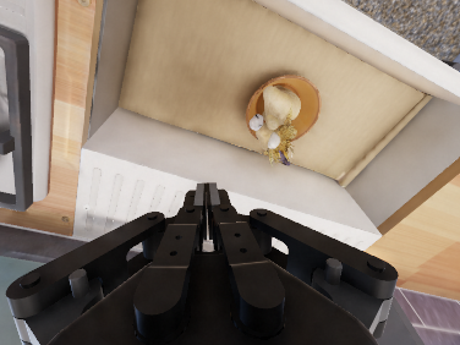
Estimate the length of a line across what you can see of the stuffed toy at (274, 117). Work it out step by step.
Actual span ≈ 7.9 cm
Edge pixels: (269, 159), (279, 85)
Apparent span = √((279 − 269)² + (159 − 85)²) = 75 px
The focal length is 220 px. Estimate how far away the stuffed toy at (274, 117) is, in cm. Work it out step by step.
Distance = focal length × actual span / apparent span = 220 × 7.9 / 75 = 23.2 cm
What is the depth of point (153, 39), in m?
0.22
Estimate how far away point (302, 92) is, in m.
0.24
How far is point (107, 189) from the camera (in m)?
0.20
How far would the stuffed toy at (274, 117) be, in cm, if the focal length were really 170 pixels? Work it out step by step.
Distance = focal length × actual span / apparent span = 170 × 7.9 / 75 = 17.9 cm
